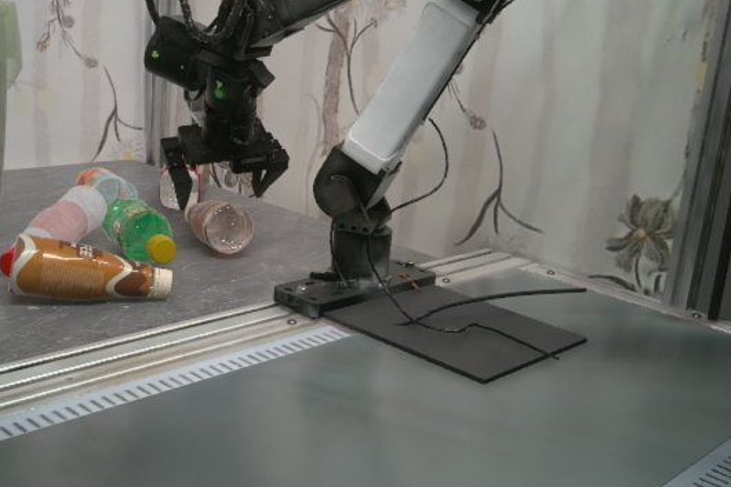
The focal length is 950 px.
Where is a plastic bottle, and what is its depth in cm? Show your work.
Pixel: (217, 229)
Opposite edges: (213, 248), (225, 201)
Size in the image = sqrt((225 - 213)^2 + (248 - 201)^2) = 49 px
Actual size: about 5.9 cm
Depth = focal length * actual size / size in the image = 950 * 5.9 / 49 = 114.4 cm
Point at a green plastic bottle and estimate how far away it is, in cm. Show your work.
Pixel: (123, 214)
Opposite edges: (118, 248), (151, 208)
Size in the image = sqrt((151 - 118)^2 + (248 - 208)^2) = 52 px
Actual size: about 5.9 cm
Depth = focal length * actual size / size in the image = 950 * 5.9 / 52 = 107.8 cm
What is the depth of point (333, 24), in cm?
145.1
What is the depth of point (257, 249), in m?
1.212
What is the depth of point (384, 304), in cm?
100.6
